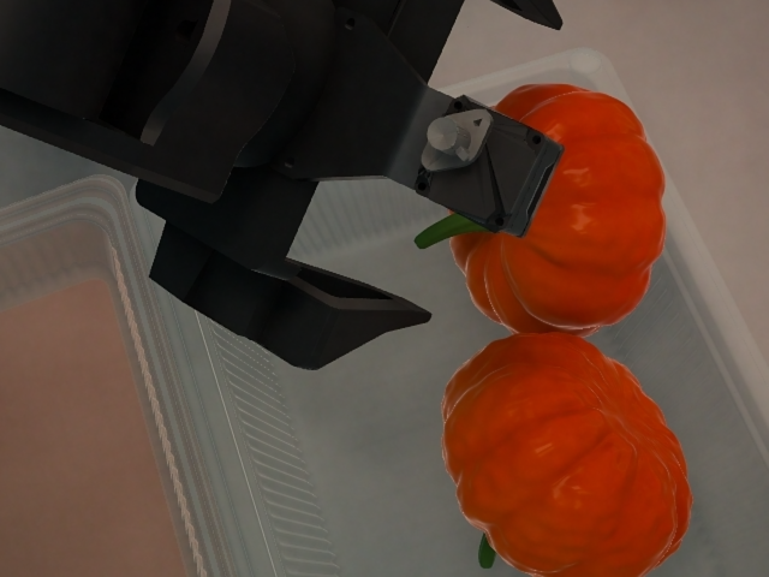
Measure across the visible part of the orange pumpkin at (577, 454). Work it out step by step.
Actual span ~ 7.9 cm
Opposite edges: (442, 454), (683, 454)
Span in pixels = 683 - 442 = 241 px
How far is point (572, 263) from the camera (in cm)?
52.0
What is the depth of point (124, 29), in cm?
38.1
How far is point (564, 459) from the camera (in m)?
0.471
